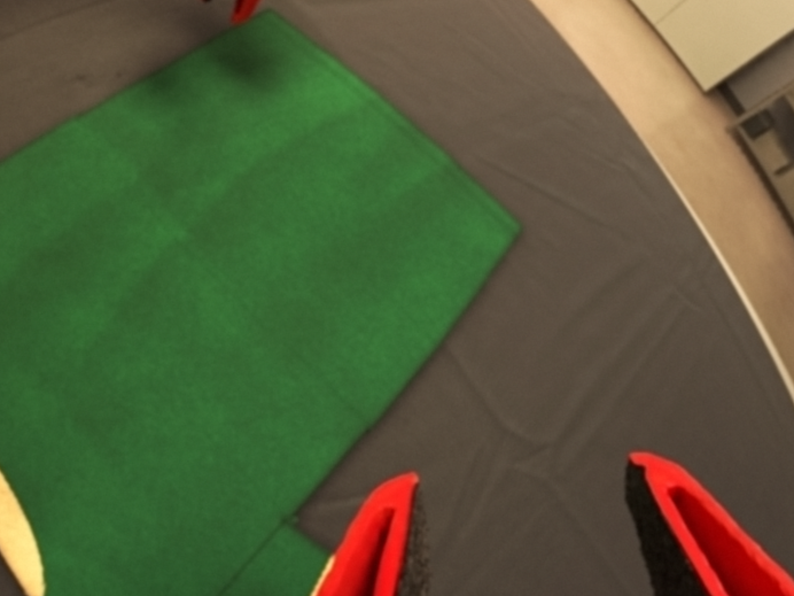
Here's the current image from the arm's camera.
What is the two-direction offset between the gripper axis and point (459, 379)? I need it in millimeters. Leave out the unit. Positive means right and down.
(-11, 122)

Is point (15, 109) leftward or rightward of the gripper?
left

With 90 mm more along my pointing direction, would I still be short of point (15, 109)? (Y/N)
Y

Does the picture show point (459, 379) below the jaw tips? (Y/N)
N

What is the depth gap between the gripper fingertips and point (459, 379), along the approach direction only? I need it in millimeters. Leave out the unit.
258

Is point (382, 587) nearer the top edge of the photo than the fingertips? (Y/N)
N

